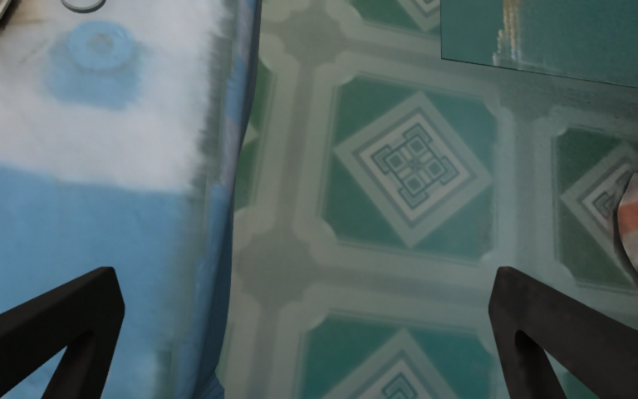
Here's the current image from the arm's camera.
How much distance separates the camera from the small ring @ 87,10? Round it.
21 centimeters, roughly.
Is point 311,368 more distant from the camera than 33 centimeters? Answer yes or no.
Yes.
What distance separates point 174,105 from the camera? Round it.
21 centimeters.
